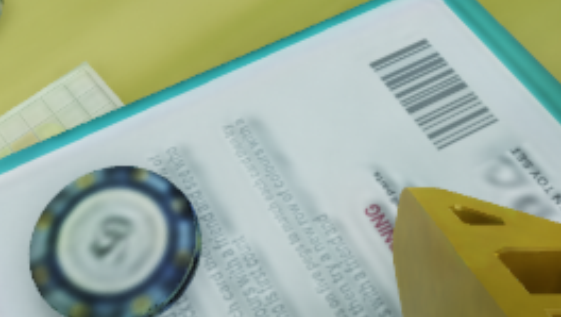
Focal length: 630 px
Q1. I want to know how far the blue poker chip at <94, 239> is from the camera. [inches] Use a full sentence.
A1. The blue poker chip at <94, 239> is at a depth of 5.9 inches.

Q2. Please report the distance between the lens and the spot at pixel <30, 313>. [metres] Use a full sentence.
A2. The distance from the camera to the spot at pixel <30, 313> is 0.148 metres.

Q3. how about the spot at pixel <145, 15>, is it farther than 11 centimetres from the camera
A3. Yes

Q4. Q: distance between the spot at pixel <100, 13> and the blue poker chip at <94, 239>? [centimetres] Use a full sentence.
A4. The segment joining the spot at pixel <100, 13> and the blue poker chip at <94, 239> has a length of 12.2 centimetres.

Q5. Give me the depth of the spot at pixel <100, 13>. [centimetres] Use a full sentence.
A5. The z-distance from the camera to the spot at pixel <100, 13> is 24.2 centimetres.

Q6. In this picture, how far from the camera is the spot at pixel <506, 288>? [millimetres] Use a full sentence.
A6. The estimated depth of the spot at pixel <506, 288> from the camera is 64 millimetres.

